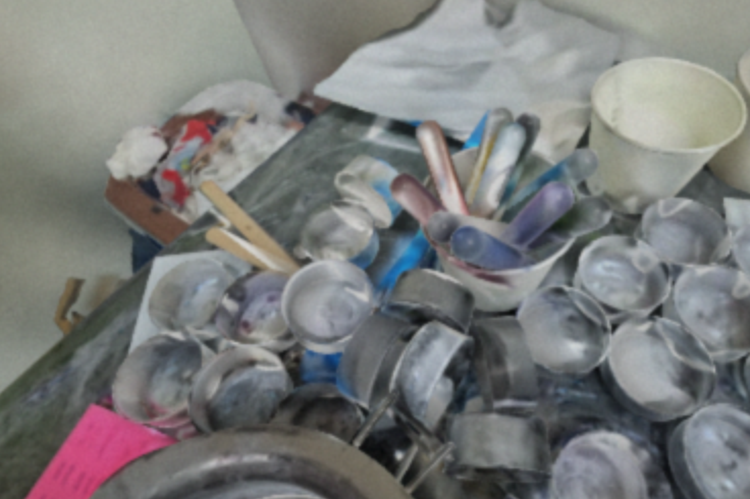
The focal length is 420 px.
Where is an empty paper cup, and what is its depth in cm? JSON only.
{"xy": [638, 153], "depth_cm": 19.8}
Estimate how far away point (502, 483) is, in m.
0.174
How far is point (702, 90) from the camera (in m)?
0.220
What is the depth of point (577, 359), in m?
0.198
